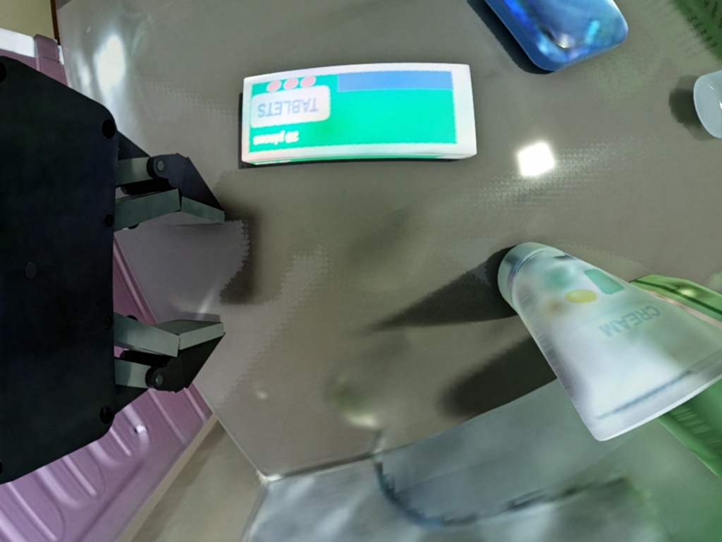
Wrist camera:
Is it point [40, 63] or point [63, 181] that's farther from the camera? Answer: point [40, 63]
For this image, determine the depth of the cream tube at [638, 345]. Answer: 67 mm
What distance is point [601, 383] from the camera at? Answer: 63 mm
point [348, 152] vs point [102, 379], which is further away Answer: point [348, 152]
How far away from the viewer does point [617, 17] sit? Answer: 103 mm
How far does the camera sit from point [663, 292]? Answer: 124 mm
